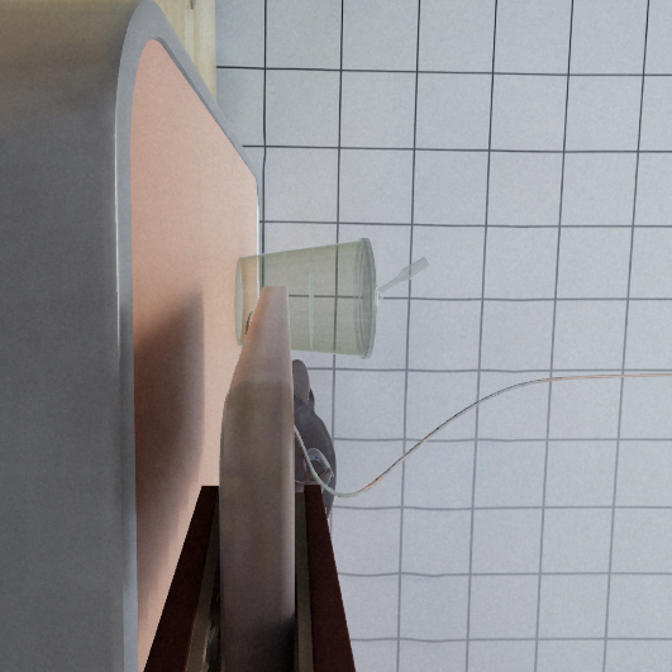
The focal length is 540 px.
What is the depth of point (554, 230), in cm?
73.2
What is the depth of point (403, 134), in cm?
71.8
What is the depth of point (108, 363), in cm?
12.4
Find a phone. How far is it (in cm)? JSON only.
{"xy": [252, 585], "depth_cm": 8.2}
